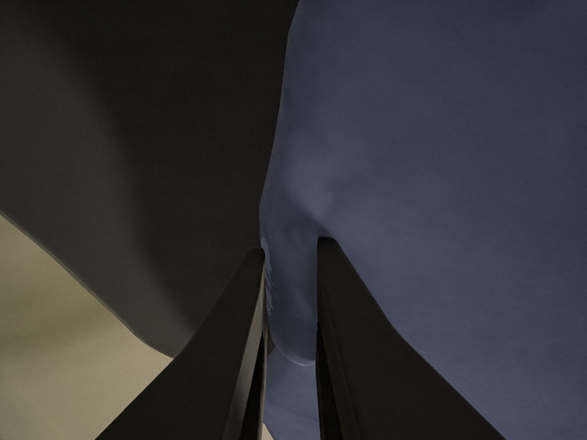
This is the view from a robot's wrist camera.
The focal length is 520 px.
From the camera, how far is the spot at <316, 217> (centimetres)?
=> 8.9 cm.
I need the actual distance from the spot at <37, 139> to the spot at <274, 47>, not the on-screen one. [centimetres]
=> 7.8 cm.
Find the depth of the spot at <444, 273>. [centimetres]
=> 9.1 cm.
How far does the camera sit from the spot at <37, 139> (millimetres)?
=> 159 mm.
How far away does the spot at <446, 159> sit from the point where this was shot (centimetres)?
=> 7.5 cm.
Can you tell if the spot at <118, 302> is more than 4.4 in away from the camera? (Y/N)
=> Y.
